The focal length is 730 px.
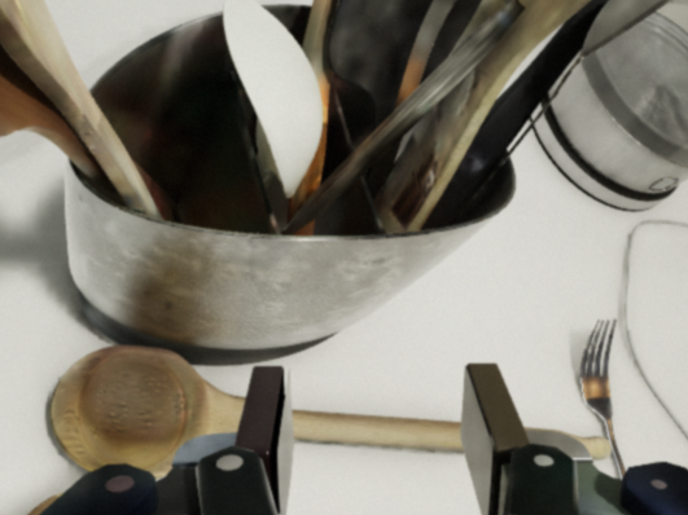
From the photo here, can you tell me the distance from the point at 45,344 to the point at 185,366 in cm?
7.1

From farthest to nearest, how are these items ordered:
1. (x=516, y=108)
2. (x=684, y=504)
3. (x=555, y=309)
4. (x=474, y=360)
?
1. (x=555, y=309)
2. (x=474, y=360)
3. (x=516, y=108)
4. (x=684, y=504)

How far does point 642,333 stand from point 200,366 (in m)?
0.342

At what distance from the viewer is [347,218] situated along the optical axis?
35.7 centimetres

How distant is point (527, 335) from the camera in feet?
1.638

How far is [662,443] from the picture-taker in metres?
0.504

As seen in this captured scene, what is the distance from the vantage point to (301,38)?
335 millimetres

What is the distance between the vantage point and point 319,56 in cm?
31.7

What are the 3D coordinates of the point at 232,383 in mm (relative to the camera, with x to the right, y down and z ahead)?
(-61, 69, 395)

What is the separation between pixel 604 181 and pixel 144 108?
1.294 ft

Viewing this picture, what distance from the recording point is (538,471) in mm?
124

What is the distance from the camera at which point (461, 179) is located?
0.361 metres

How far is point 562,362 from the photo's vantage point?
0.501 meters

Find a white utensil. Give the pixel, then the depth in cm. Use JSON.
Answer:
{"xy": [272, 62], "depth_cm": 25.5}

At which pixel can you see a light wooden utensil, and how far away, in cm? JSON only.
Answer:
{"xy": [25, 20], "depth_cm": 18.4}

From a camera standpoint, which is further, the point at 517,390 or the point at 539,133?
the point at 539,133

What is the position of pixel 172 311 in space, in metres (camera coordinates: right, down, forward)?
(-0.074, 0.023, 0.315)

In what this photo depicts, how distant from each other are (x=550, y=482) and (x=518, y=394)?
0.364 m

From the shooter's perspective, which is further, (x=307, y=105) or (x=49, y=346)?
(x=49, y=346)
